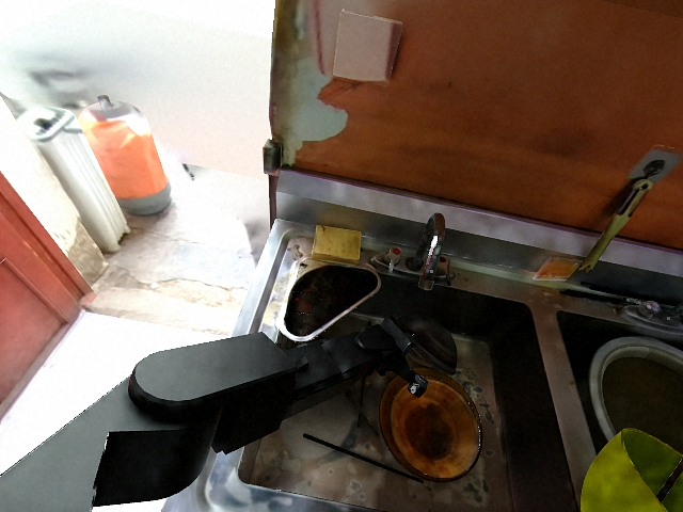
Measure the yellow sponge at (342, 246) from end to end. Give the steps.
True size ≈ 9.6 cm
Edge pixels: (313, 242), (359, 249)
Apparent size = √((359 - 313)² + (249 - 242)²) = 47 px
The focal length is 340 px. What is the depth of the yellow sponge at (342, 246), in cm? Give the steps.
Depth = focal length · true size / apparent size = 340 · 9.6 / 47 = 69.4 cm
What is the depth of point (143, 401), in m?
0.29
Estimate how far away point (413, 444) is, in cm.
65.5
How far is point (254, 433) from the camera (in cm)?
39.0
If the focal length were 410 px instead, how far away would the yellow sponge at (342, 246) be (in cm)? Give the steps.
Depth = focal length · true size / apparent size = 410 · 9.6 / 47 = 83.7 cm
